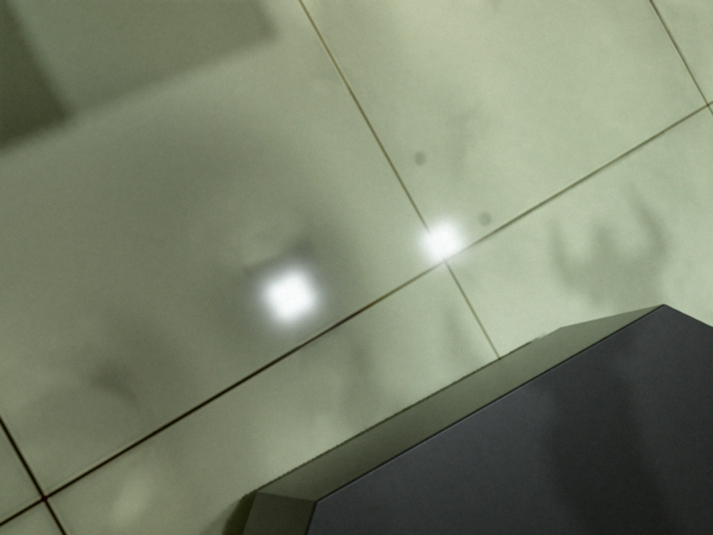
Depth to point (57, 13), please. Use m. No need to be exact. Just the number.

1.06

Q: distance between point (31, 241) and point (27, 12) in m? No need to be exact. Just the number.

0.29

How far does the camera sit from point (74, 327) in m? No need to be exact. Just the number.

1.00

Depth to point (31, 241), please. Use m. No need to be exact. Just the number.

1.00

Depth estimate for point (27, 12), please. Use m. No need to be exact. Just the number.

1.05

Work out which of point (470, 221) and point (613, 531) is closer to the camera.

point (613, 531)

